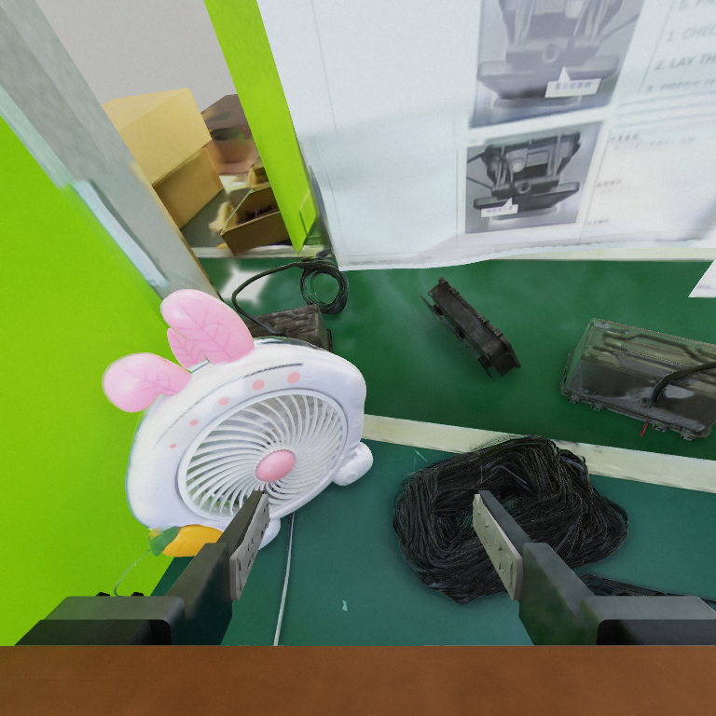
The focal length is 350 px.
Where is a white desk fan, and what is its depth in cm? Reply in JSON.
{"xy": [311, 398], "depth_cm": 40.5}
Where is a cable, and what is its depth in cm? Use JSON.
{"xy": [278, 628], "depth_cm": 39.7}
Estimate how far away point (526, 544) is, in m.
0.105
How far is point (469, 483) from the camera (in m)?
0.425
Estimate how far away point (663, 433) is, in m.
0.466
